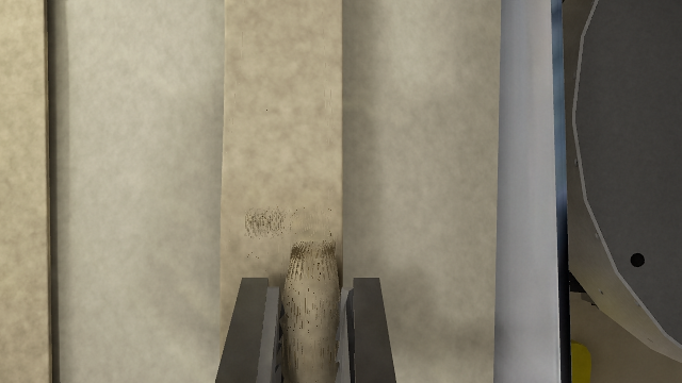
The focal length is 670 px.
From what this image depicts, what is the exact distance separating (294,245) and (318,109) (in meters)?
0.029

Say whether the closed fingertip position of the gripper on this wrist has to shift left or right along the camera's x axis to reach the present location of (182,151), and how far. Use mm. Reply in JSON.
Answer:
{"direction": "left", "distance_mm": 35}

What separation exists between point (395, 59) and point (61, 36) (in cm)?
8.5

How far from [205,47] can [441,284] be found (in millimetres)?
84

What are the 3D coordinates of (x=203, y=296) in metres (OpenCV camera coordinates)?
(-0.035, 0.026, 0.167)

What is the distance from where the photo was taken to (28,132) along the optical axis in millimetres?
164

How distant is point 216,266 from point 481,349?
70 millimetres

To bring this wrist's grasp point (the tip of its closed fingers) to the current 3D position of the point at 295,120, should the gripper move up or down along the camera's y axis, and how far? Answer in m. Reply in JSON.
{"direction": "up", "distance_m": 0.035}

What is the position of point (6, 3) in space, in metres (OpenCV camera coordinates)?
(-0.083, -0.047, 0.165)

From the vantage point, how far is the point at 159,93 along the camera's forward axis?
0.168m

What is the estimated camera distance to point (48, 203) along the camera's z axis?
6.49 inches

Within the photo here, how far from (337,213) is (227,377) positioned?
0.040 meters

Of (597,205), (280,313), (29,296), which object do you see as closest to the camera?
(280,313)

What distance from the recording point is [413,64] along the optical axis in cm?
16.8

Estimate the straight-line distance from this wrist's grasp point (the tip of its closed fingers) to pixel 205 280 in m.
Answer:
0.059

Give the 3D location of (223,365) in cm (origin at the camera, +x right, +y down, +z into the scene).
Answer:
(-1.7, 2.6, 9.8)

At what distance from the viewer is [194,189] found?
0.551 ft

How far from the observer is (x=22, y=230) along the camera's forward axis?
0.164 meters

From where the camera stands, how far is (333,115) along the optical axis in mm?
132

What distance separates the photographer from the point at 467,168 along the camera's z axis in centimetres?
16.8

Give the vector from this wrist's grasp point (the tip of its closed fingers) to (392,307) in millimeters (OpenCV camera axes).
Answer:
(18, 8, 51)

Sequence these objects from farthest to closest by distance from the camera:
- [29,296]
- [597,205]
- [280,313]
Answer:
1. [597,205]
2. [29,296]
3. [280,313]

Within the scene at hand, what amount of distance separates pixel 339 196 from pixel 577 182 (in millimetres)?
505

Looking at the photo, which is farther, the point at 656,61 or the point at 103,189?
the point at 656,61

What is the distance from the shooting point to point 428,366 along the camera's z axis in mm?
167

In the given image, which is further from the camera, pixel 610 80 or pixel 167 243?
pixel 610 80

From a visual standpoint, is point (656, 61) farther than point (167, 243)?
Yes
